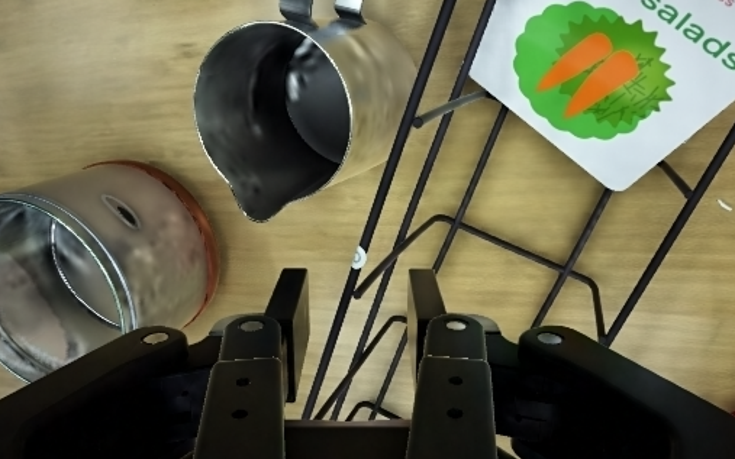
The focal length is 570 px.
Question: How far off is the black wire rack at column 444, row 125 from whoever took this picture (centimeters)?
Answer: About 23.2cm

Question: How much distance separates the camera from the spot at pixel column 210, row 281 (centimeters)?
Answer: About 34.7cm

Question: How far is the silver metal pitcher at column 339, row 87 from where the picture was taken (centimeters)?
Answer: About 29.3cm

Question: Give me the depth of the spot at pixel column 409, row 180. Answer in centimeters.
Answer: About 29.9cm

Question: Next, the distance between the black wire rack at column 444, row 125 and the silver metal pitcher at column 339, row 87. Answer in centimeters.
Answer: About 8.1cm

